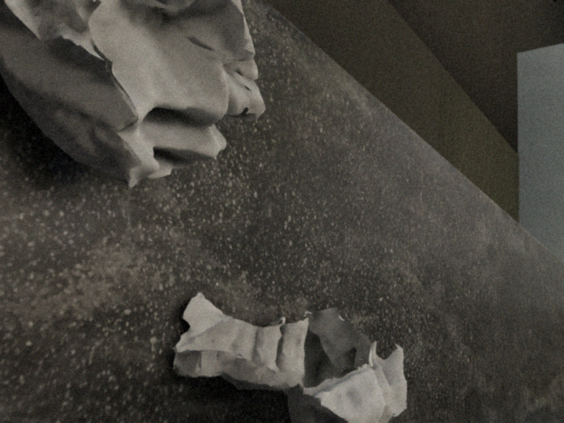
**Question:** From the camera, how far is point 524,363?
**Answer:** 89.5cm, roughly.

**Question:** the crumpled white paper @ 297,360 vs point 426,184, which is further away
**Answer:** It's point 426,184.

**Question:** Which sits in front relative to the camera, point 62,361 or point 543,415?
**Answer:** That's point 62,361.

**Question:** From the camera's point of view, is point 146,292 more than 70cm away? Yes or no?
**Answer:** No

